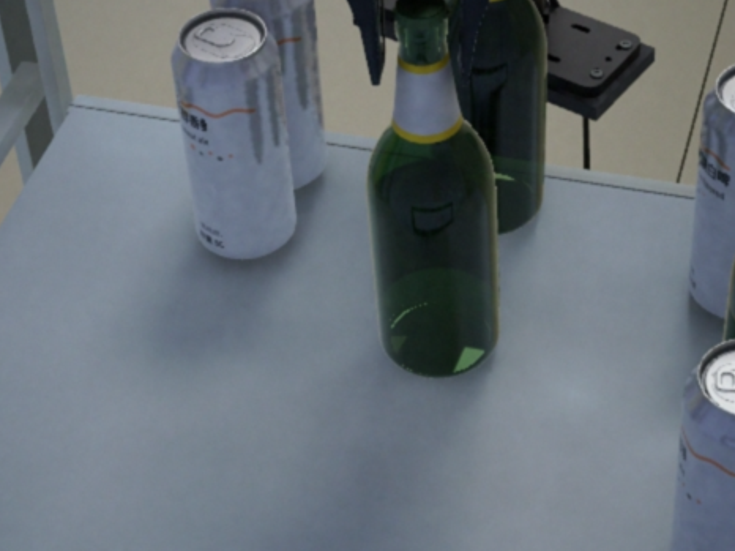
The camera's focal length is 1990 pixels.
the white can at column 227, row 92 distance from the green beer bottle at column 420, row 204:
6.2 inches
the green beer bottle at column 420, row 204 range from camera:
43.9 inches
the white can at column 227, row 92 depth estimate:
47.1 inches
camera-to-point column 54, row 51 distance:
54.7 inches
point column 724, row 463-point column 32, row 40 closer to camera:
Point column 724, row 463
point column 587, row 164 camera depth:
62.5 inches
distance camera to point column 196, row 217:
50.9 inches
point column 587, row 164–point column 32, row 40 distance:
18.1 inches
